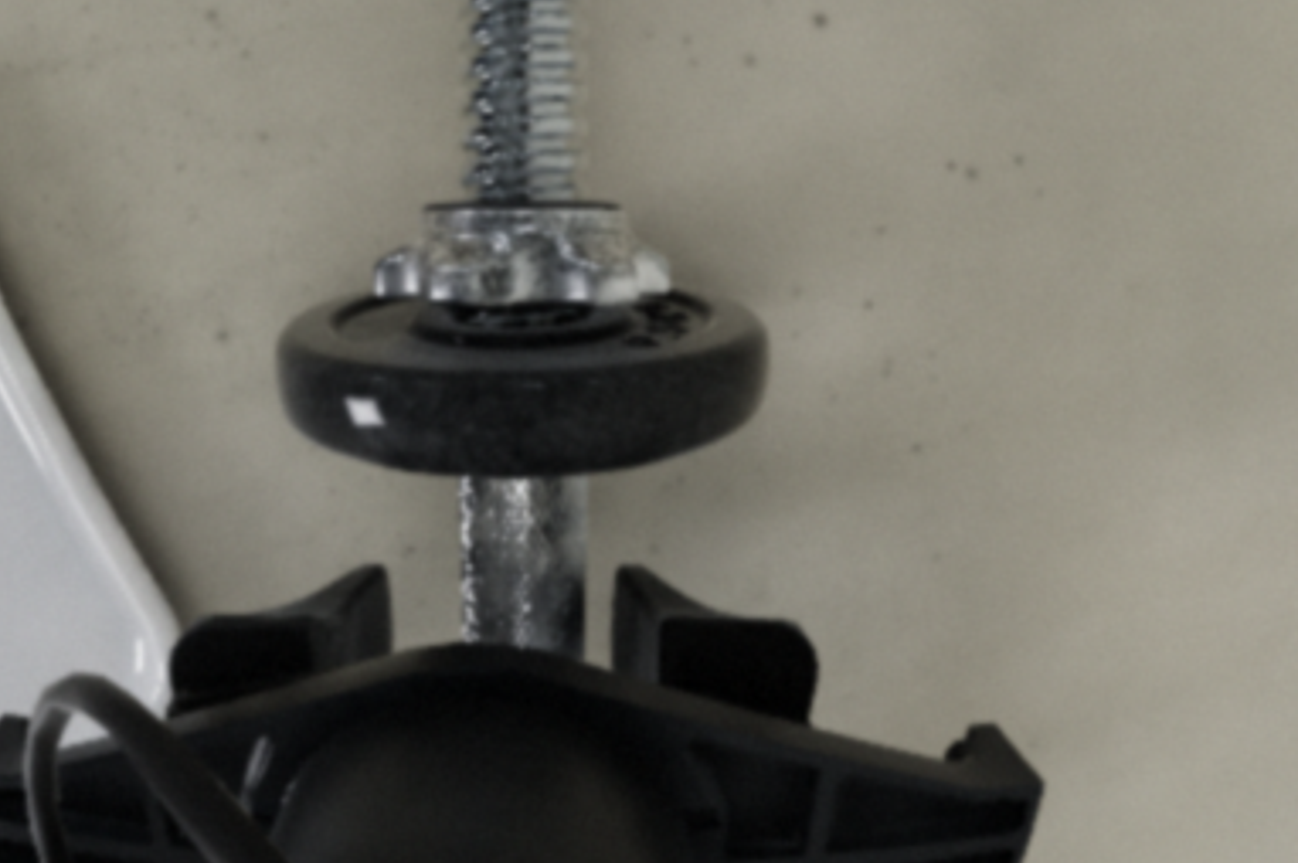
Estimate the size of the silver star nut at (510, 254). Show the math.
True span ≈ 5.1 cm
Endpoints: (384, 254), (662, 254)
Span in the image = 662 - 384 = 278 px
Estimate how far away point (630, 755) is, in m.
0.109
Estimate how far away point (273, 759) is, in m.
0.110
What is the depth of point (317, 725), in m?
0.109
